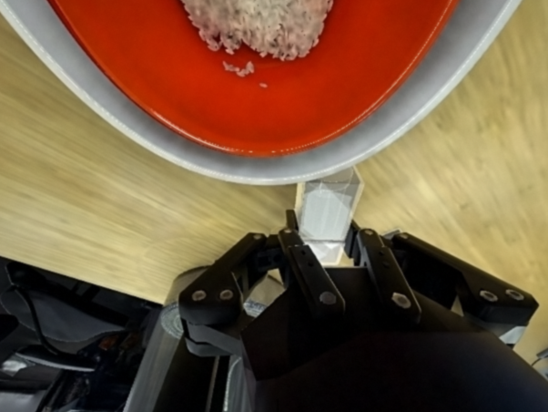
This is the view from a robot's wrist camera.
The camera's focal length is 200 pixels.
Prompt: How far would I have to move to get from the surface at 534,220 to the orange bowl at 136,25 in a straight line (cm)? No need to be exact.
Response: Approximately 32 centimeters

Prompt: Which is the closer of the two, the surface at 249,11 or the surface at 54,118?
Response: The surface at 249,11

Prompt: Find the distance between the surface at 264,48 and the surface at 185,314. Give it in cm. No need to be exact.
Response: Approximately 12 centimeters

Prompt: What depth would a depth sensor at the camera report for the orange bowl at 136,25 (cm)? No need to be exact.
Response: Approximately 7 centimeters

